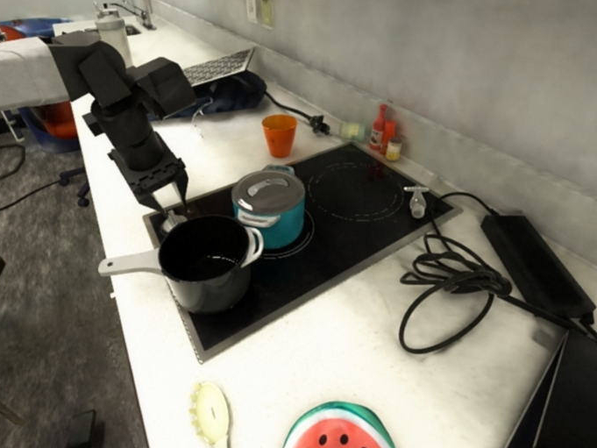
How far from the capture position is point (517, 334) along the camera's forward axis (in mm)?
436

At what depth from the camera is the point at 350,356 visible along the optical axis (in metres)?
0.413

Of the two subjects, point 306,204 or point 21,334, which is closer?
point 306,204

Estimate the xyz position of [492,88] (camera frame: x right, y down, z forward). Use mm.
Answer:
(323, -231, 526)

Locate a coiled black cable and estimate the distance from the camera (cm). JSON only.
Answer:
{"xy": [506, 283], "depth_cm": 41.5}

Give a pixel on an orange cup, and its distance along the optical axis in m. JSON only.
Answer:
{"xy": [273, 124], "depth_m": 0.723}

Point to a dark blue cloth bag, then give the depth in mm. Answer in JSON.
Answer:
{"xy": [235, 95], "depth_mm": 839}

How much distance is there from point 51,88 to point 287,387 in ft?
1.316

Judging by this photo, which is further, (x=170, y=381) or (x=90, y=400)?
(x=90, y=400)

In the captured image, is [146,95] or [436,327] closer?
[146,95]

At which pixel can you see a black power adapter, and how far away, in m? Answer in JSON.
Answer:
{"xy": [542, 267], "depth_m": 0.474}

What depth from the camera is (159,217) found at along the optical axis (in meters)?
0.572

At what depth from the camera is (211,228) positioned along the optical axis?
473 millimetres

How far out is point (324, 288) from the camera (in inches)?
18.62

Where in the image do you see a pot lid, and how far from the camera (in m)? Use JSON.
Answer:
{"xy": [275, 192], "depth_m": 0.484}

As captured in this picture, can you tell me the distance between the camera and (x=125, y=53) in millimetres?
1049

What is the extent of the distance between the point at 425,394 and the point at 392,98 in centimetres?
56.9

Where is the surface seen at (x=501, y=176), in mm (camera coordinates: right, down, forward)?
(348, -89, 565)

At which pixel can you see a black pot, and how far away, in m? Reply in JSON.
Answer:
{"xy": [220, 249], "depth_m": 0.501}

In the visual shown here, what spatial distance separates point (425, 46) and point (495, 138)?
21.5cm

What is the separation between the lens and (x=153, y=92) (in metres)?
0.379

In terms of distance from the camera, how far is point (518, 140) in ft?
1.743

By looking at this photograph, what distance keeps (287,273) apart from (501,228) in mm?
345
